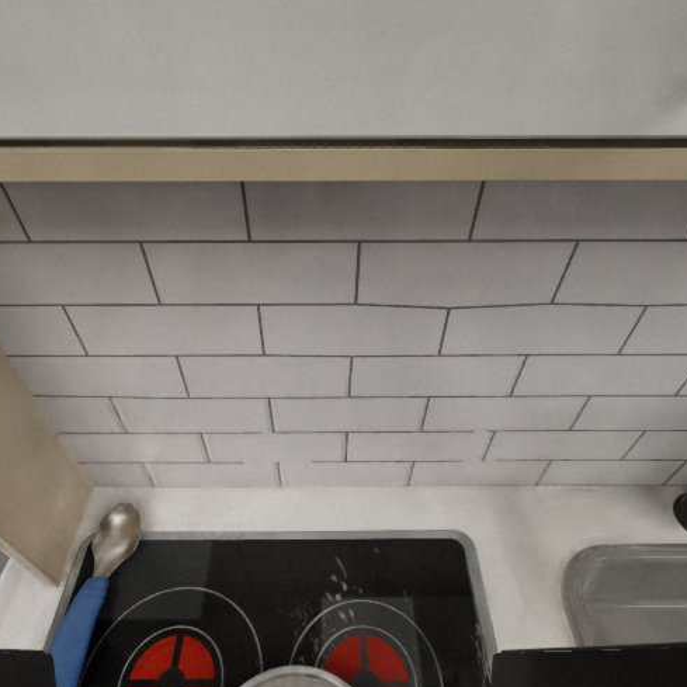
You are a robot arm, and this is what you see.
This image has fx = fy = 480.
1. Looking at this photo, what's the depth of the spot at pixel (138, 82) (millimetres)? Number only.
113
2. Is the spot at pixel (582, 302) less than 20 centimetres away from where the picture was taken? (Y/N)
N
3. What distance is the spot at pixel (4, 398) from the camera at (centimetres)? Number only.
26.4
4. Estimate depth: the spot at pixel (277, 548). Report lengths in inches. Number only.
13.3
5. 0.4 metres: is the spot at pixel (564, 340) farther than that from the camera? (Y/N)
N
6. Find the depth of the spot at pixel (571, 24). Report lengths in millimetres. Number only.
109
